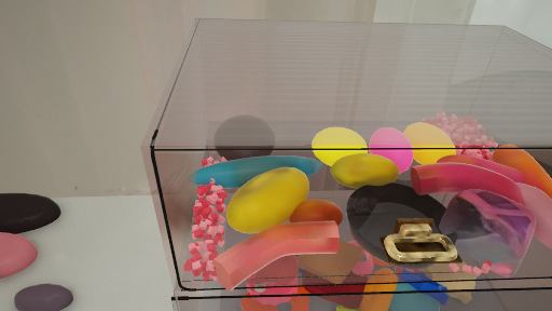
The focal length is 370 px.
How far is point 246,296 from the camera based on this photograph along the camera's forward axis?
267 mm

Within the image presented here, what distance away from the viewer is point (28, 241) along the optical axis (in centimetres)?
43.0

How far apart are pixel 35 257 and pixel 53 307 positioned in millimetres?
84

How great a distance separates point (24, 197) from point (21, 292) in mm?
158

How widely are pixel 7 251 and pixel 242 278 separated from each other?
0.33 metres

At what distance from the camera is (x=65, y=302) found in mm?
377

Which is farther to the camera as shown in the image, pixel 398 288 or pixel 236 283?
pixel 398 288

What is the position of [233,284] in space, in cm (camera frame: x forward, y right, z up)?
(24.0, -2.8, -8.3)

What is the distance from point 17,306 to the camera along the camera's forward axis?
14.59 inches

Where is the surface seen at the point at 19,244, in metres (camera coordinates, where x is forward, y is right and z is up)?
(0.422, -0.291, -0.101)

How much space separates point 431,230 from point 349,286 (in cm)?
17.8

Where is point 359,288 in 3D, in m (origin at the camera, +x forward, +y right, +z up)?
(0.381, 0.086, -0.136)

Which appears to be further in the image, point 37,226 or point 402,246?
point 37,226

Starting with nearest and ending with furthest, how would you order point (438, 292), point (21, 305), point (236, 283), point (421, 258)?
1. point (421, 258)
2. point (236, 283)
3. point (438, 292)
4. point (21, 305)

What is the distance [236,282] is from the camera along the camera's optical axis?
0.794 feet

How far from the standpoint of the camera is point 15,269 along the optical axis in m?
0.41

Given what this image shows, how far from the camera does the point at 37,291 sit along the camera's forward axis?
0.37 meters

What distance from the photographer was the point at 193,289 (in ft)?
0.82

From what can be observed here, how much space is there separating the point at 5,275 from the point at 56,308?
3.30 inches

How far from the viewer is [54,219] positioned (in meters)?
0.48

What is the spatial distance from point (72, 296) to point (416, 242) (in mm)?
350

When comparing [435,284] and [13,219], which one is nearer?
[435,284]

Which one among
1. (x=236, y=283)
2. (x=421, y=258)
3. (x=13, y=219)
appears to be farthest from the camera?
(x=13, y=219)
